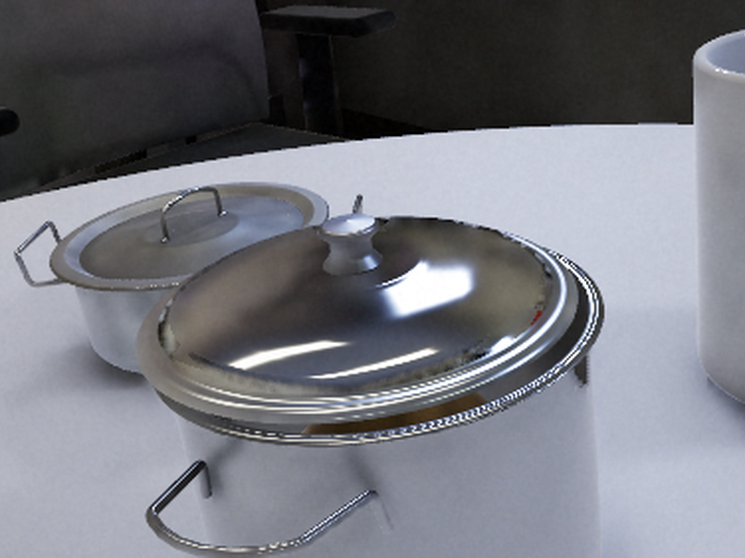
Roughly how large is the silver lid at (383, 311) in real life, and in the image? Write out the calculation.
Actual size ≈ 9.1 cm
Edge pixels: (136, 361), (570, 274)
Apparent size = √((570 − 136)² + (361 − 274)²) = 443 px
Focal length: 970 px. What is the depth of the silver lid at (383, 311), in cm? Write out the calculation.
Depth = focal length × actual size ÷ apparent size = 970 × 9.1 ÷ 443 = 19.9 cm
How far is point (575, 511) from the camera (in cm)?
19.7
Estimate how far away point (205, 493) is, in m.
0.187
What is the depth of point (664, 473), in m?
0.258
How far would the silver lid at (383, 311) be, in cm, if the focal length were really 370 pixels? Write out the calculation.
Depth = focal length × actual size ÷ apparent size = 370 × 9.1 ÷ 443 = 7.6 cm
